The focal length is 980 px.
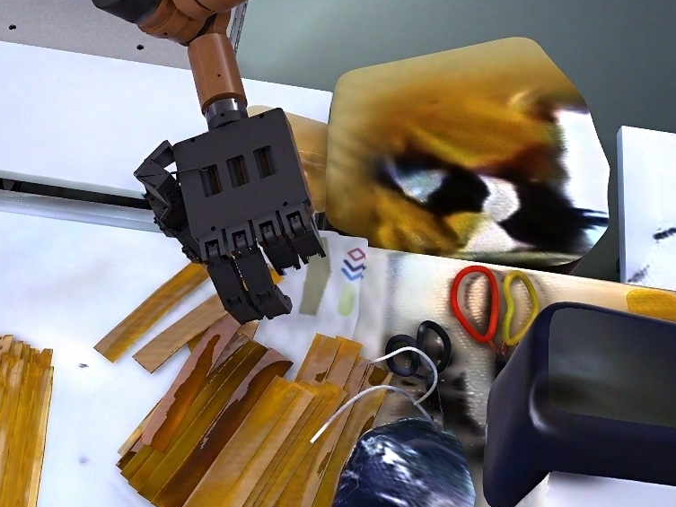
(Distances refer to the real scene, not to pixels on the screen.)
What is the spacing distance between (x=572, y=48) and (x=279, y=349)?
60.75 inches

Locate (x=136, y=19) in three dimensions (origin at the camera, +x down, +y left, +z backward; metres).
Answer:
(-0.250, 0.215, -1.046)

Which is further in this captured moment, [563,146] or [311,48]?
[311,48]

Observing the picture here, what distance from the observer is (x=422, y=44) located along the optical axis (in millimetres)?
2355

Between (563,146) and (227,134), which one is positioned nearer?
(227,134)

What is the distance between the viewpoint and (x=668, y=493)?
89.5 cm

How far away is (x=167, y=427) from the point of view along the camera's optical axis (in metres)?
1.065

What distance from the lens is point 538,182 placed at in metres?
1.535

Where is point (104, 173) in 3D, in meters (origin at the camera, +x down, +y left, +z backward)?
(-0.129, 0.376, -1.581)

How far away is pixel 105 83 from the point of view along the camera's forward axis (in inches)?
65.62

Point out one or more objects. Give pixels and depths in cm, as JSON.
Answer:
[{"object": "reddish-brown fabric strip", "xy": [194, 369], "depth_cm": 109.9}, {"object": "black handled scissors", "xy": [436, 328], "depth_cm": 115.5}]

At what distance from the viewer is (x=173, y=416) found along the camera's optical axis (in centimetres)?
107.2

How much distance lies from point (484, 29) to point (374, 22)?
270mm

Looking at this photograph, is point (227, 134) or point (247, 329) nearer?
point (227, 134)

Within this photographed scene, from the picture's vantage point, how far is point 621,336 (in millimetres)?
903

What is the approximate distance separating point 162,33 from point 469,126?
64.2 centimetres

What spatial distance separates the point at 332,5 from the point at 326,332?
1.424 meters

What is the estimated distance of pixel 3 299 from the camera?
3.707 feet
